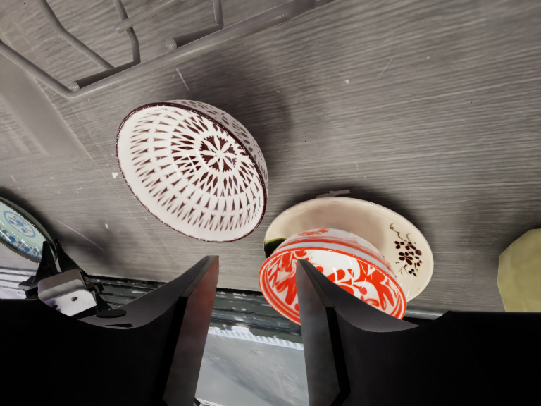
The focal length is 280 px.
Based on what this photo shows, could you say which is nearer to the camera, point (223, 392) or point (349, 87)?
point (349, 87)

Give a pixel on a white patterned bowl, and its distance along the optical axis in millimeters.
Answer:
(218, 166), 239 millimeters

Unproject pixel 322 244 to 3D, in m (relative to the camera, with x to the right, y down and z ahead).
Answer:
(0.036, 0.029, 0.192)

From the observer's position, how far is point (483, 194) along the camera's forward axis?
19.9 cm

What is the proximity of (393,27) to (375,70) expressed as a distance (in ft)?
0.077

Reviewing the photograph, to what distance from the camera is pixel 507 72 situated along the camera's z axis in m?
0.153

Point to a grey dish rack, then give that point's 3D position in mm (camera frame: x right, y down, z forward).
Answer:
(93, 86), at (-78, -51, 121)

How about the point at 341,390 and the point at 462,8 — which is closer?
the point at 341,390

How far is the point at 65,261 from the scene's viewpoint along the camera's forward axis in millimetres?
396

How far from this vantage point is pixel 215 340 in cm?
51.1

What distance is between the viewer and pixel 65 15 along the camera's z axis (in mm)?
209

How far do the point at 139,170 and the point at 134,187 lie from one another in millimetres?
13

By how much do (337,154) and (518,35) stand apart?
0.115 metres

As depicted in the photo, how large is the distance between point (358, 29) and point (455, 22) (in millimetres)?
49

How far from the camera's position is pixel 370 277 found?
244 mm

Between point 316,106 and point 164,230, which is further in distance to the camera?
point 164,230

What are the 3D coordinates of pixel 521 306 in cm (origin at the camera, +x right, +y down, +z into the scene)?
(15.6, 6.4, 17.2)

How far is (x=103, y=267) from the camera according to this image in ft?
1.515

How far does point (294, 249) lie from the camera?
19.6 centimetres
